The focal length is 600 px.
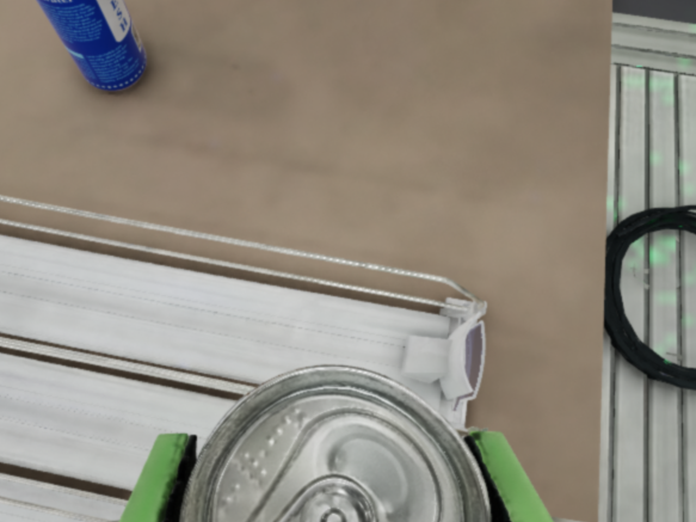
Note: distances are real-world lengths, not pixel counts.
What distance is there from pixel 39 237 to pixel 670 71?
2.093 ft

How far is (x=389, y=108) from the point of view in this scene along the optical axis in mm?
465

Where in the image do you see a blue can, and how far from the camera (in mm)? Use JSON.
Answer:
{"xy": [94, 38], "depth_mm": 392}

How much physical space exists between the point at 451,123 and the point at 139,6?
272mm

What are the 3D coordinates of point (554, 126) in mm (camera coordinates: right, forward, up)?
(157, 468, 103)

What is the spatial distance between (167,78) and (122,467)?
0.945 ft

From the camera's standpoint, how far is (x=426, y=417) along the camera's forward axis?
0.112 meters

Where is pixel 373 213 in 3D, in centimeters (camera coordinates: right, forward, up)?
(1.8, 43.9, 3.5)

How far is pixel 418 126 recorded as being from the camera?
462mm

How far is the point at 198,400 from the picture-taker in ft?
1.260

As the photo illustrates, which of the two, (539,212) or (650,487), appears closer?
(539,212)

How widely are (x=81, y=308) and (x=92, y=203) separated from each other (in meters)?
0.081

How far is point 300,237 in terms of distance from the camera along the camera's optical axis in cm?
43.0

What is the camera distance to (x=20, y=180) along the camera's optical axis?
0.430 meters

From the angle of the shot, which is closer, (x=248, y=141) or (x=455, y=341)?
(x=455, y=341)

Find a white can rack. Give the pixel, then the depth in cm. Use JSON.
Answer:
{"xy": [211, 317], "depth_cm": 40.0}

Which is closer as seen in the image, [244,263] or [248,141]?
[244,263]

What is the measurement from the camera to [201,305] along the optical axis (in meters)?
0.401

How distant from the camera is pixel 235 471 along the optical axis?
0.355 ft
